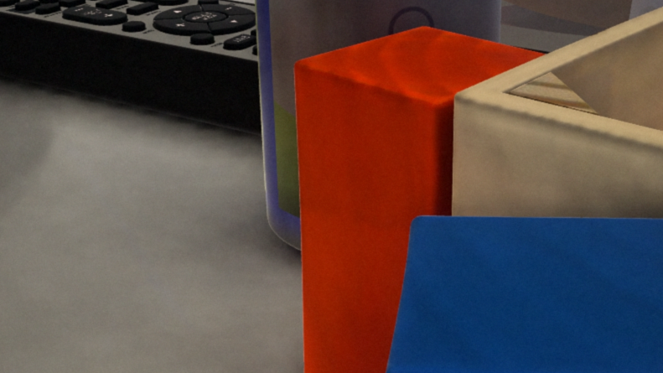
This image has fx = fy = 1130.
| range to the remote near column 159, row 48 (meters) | 0.307 |
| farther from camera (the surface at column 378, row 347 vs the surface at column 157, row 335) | surface at column 157, row 335 |
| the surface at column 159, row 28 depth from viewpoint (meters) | 0.320 |
